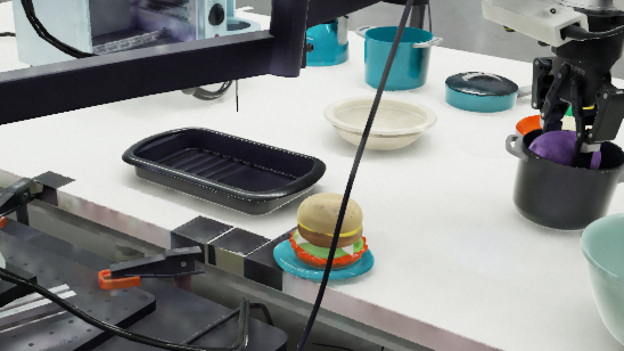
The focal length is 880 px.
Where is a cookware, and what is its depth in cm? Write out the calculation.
Pixel: (476, 82)
Opposite edges: (446, 84), (516, 84)
Span in pixels = 516 − 446 = 70 px
Actual span ≈ 10.9 cm
Depth = focal length × actual span ÷ span in pixels = 880 × 10.9 ÷ 70 = 137.0 cm
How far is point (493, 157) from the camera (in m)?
1.19
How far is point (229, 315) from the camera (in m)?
0.90
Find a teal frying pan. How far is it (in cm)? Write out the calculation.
Pixel: (483, 105)
Opposite edges: (444, 97), (515, 99)
Span in pixels = √((515 − 444)² + (99 − 97)²) = 71 px
Actual span ≈ 10.8 cm
Depth = focal length × actual span ÷ span in pixels = 880 × 10.8 ÷ 71 = 133.9 cm
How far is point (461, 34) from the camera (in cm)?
186.5
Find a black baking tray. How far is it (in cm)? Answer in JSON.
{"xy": [268, 177], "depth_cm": 111.9}
